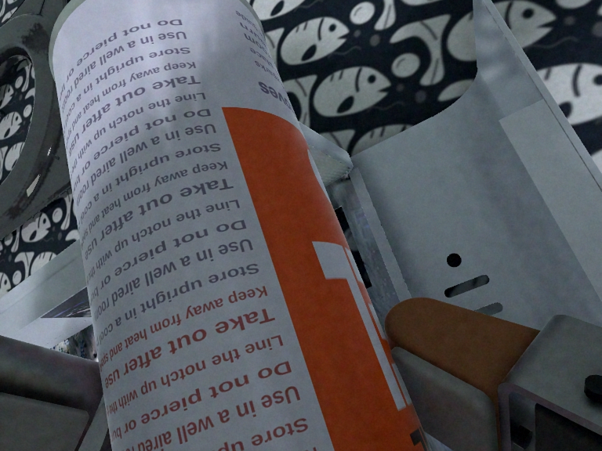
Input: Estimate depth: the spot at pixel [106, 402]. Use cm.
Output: 9.0 centimeters
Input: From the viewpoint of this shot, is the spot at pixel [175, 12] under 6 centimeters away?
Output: No
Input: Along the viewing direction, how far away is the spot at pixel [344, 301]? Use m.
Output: 0.091 meters
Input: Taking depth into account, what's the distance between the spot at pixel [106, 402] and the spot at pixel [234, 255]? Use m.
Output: 0.040 meters
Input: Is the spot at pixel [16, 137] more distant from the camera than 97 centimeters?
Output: No
